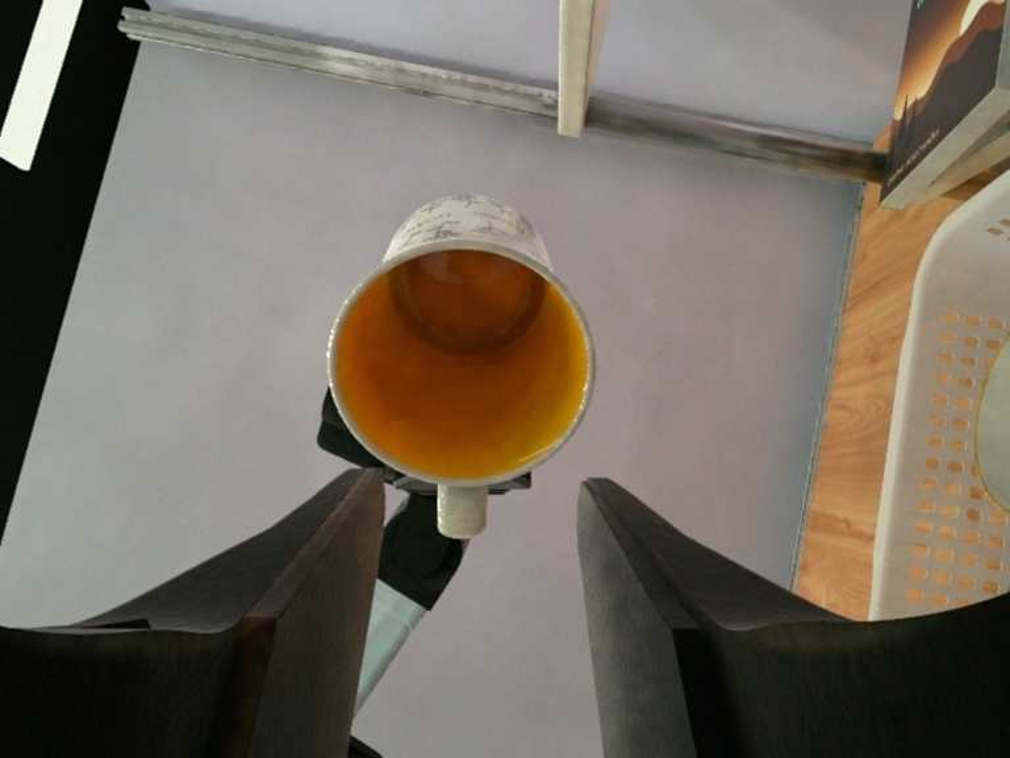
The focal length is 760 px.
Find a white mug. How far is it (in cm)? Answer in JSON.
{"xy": [505, 350], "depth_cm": 35.5}
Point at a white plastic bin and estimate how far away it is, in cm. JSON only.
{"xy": [969, 257], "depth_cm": 43.0}
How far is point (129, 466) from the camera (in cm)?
94.4
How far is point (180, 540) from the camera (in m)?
0.932
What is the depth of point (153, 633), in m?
0.057
